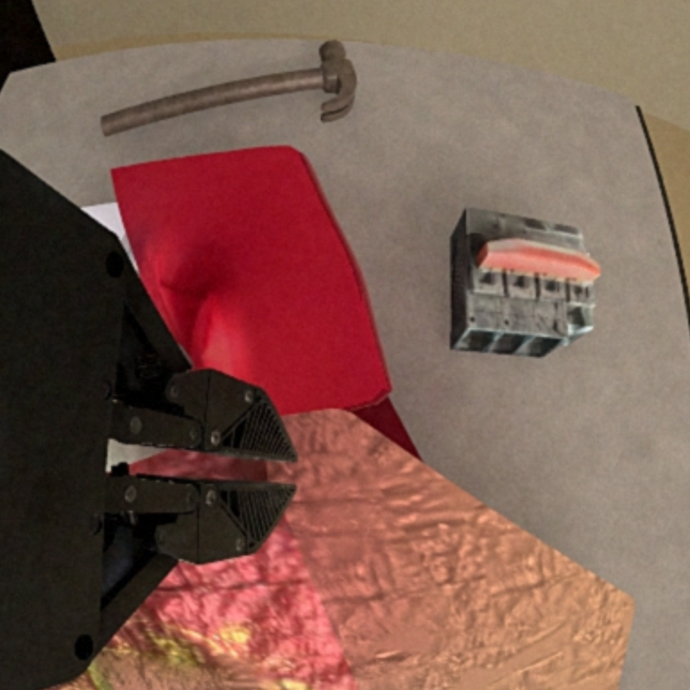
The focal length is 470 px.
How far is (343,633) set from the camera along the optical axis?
0.750 ft

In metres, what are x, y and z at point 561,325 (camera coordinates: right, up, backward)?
(0.154, 0.016, -0.311)

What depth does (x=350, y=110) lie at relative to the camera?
0.422m

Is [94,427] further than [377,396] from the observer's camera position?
No

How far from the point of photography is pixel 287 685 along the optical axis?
0.232 m

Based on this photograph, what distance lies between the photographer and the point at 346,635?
0.751ft

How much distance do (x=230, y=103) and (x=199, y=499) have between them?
403 mm

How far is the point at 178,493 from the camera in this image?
0.118m

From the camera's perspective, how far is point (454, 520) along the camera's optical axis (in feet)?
0.752

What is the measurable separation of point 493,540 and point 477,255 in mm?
191

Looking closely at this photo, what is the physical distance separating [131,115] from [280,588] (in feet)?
1.373

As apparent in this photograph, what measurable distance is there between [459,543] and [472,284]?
17.1 centimetres

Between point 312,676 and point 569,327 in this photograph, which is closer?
point 312,676

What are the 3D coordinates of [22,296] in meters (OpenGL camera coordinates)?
(-0.050, 0.008, -0.061)

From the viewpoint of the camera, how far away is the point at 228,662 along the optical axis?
22.9cm

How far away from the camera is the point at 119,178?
0.333 meters

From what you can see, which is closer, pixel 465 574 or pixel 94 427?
pixel 94 427
